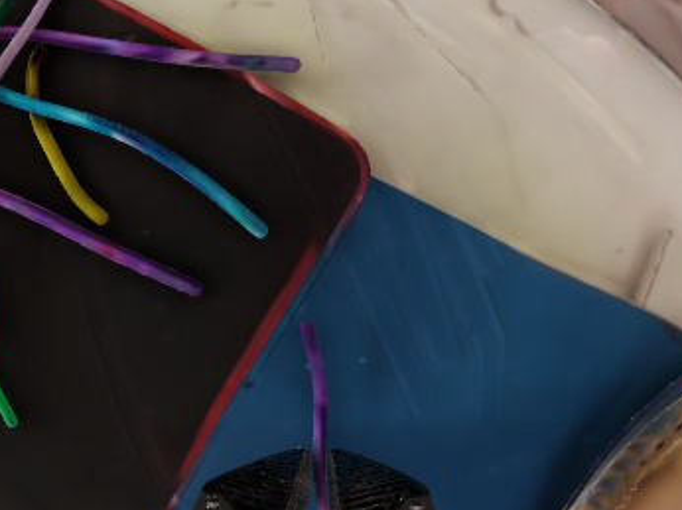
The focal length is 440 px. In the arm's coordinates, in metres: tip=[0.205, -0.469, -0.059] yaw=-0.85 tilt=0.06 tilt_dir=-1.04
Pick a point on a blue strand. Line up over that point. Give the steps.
Blue strand: at (156, 148)
Spot straight below the gripper: (316, 430)
Gap right in the image ~ -0.062 m
Gap up in the image ~ 0.119 m
Image right, in the arm's axes = (cos(yaw), sin(yaw)) = (cos(-0.85), sin(-0.85)) = (0.660, -0.751)
Image up, in the arm's axes = (-sin(yaw), cos(yaw)) = (0.751, 0.660)
Move = gap right * image right + gap up * image up = -0.062 * (0.660, -0.751) + 0.119 * (0.751, 0.660) = (0.048, 0.125) m
Target = tip + move = (0.205, -0.469) + (0.048, 0.125) = (0.253, -0.344) m
Distance to move = sqrt(0.048**2 + 0.125**2) = 0.134 m
Lined up to begin with (within 0.02 m)? 0.134 >= 0.02, so no
